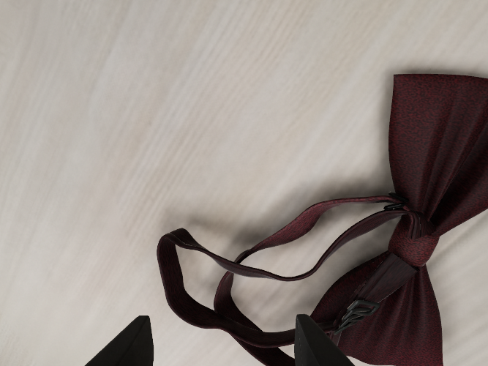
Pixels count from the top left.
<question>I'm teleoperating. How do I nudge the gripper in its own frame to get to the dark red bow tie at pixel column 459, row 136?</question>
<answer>0.076m to the right, then 0.042m up, then 0.043m forward</answer>
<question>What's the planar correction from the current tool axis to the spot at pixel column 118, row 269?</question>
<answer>0.057m to the left, then 0.043m down</answer>
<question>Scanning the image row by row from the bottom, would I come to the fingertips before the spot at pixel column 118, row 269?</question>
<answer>yes</answer>
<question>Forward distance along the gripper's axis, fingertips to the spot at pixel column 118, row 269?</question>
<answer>0.086m</answer>
